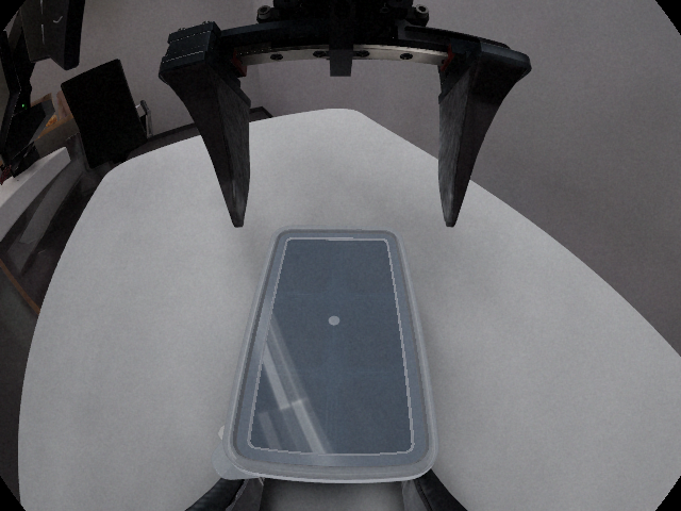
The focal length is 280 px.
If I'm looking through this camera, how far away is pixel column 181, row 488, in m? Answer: 0.075 m.
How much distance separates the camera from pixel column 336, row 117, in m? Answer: 0.427 m.
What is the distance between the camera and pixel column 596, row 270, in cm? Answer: 36.4 cm.
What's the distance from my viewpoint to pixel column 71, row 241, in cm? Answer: 20.2 cm.
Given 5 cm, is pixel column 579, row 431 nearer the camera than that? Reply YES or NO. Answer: NO.
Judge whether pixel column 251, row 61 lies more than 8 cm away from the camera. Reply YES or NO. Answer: YES.
